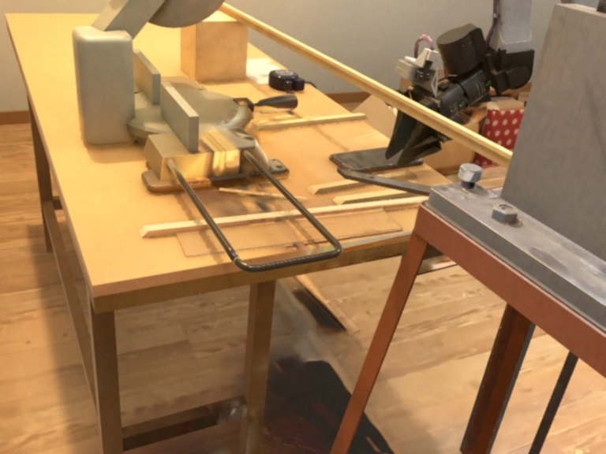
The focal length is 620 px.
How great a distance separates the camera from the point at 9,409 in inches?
62.50

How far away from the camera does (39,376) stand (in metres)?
1.697

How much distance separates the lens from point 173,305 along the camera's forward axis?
202.6cm

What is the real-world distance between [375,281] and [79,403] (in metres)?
1.094

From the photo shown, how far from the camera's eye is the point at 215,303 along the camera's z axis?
2058 mm

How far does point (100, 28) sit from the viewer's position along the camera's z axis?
3.408ft

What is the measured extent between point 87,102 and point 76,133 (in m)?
0.112

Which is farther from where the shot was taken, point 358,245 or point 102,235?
point 358,245

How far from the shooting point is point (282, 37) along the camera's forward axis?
1.265 m

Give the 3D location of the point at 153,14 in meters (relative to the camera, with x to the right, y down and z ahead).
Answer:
(-0.260, -0.370, 1.082)

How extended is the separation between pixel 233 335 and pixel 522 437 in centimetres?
87.7

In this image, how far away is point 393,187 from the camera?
2.386 feet

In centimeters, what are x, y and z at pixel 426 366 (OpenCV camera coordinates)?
(37.5, 42.3, 188.8)

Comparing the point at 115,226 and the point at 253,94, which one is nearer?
the point at 115,226

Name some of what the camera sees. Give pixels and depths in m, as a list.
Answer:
- dark blue tape measure (274, 80): 1.461 m
- metal stand (504, 250): 0.611 m
- long pale wood strip (490, 154): 0.832 m
- benchtop mitre saw (182, 114): 0.991 m

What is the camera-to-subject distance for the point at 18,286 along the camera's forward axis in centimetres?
203.3

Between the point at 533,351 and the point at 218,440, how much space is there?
41.68 inches

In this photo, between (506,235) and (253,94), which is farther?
(253,94)
